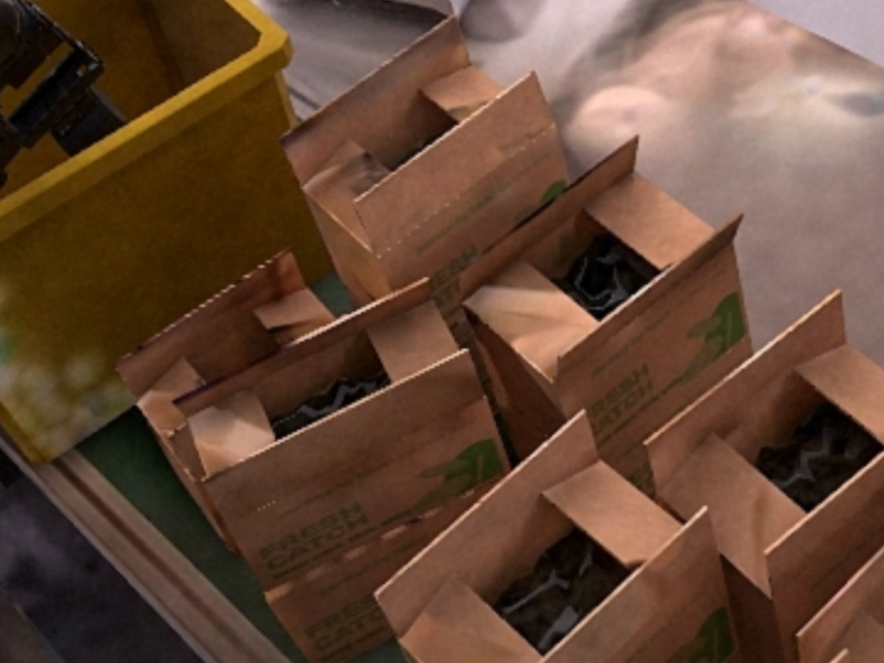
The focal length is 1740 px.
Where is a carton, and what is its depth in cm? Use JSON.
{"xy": [637, 298], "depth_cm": 121.3}
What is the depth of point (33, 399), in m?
1.52
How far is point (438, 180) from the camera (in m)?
1.32
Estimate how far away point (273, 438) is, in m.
1.26
